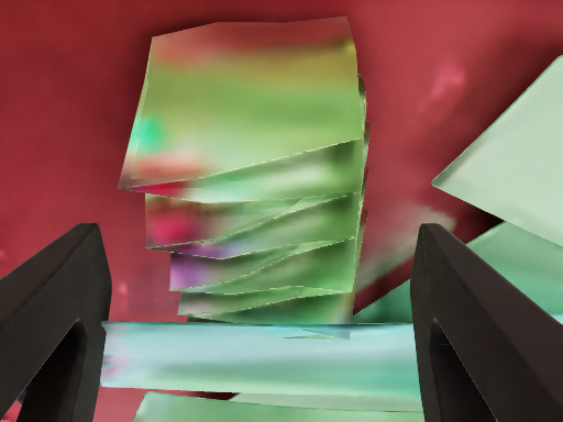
Measured at the fingertips, my distance to the surface at (485,247) is 5.2 cm.
Along where the gripper points, the separation between its tips and the surface at (340,401) is 2.5 cm.
In this image, the surface at (187,99) sits on the gripper's left.
Depth-wise, along the approach, the surface at (187,99) lies in front of the fingers by 0.7 cm.
